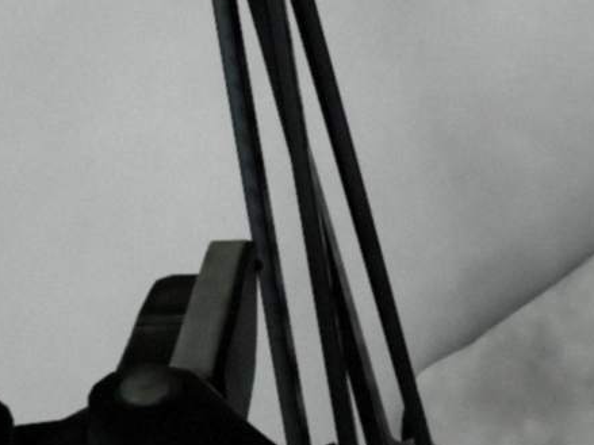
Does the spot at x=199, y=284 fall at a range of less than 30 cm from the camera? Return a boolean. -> True
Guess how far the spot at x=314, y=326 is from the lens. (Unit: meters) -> 0.529
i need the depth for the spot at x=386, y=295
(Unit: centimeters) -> 30.3
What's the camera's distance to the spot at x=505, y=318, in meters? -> 0.522
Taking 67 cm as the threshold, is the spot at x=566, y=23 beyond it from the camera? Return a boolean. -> False
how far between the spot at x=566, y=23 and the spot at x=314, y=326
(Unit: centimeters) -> 18.4
